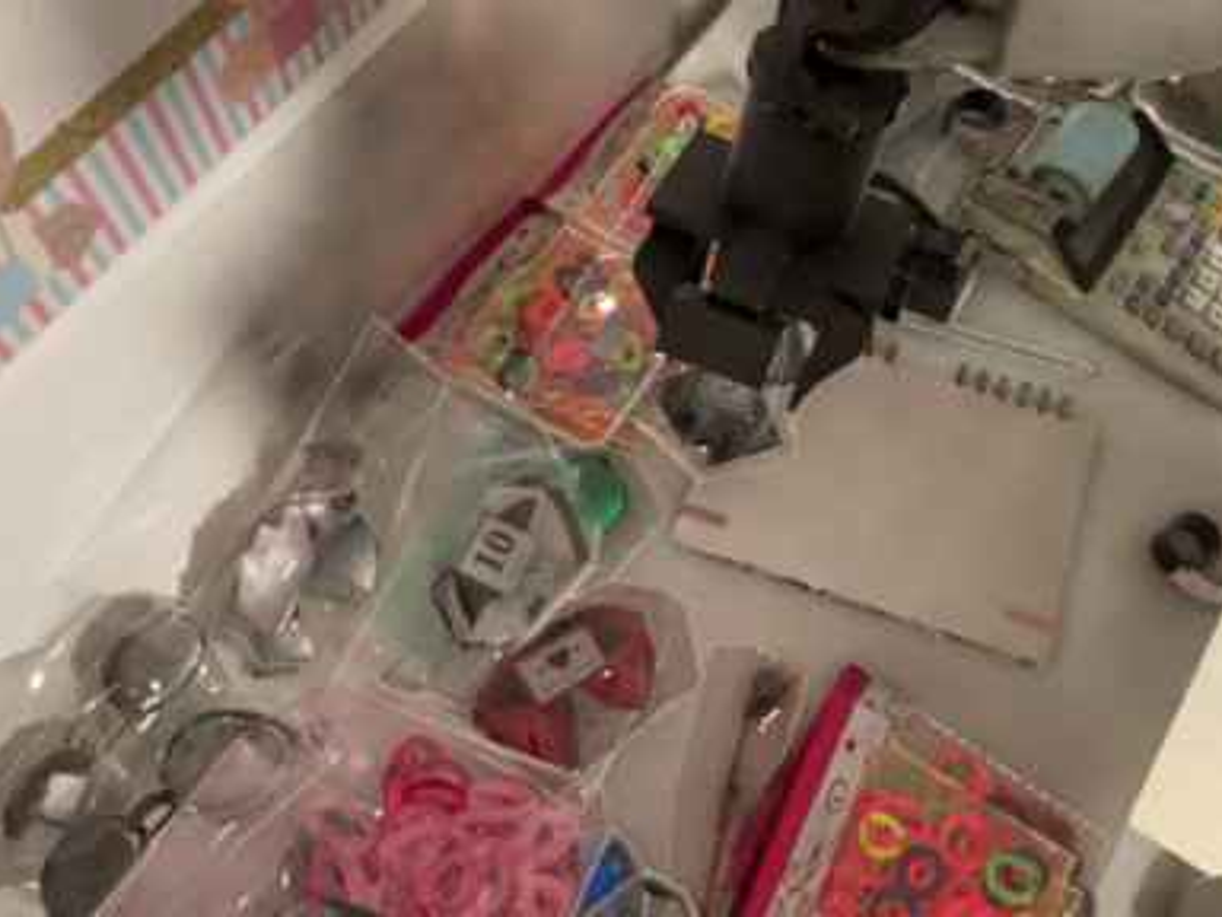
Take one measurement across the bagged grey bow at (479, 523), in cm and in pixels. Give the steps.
True size ≈ 11.9 cm
Endpoints: (381, 630), (553, 444)
Size in the image = sqrt((553 - 381)^2 + (630 - 444)^2) = 253 px
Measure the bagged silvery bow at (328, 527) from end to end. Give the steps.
True size ≈ 15.7 cm
Endpoints: (248, 650), (434, 366)
Size in the image = sqrt((434 - 248)^2 + (650 - 366)^2) = 339 px
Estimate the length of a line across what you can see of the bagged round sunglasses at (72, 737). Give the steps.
True size ≈ 7.6 cm
Endpoints: (21, 653), (114, 805)
Size in the image = sqrt((114 - 21)^2 + (805 - 653)^2) = 178 px
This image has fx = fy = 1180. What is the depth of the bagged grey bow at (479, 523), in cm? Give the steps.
Distance = focal length * true size / size in the image = 1180 * 11.9 / 253 = 55.5 cm
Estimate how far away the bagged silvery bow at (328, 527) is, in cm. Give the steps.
Distance = focal length * true size / size in the image = 1180 * 15.7 / 339 = 54.6 cm
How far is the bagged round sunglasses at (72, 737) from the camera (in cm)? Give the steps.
Distance = focal length * true size / size in the image = 1180 * 7.6 / 178 = 50.4 cm
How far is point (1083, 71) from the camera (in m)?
0.43
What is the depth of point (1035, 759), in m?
0.60
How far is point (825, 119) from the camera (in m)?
0.42
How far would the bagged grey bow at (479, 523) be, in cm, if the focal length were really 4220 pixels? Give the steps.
Distance = focal length * true size / size in the image = 4220 * 11.9 / 253 = 198.5 cm
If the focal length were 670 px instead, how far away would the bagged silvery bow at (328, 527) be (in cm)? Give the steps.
Distance = focal length * true size / size in the image = 670 * 15.7 / 339 = 31.0 cm
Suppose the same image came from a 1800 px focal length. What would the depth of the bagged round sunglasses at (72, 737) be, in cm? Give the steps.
Distance = focal length * true size / size in the image = 1800 * 7.6 / 178 = 76.9 cm
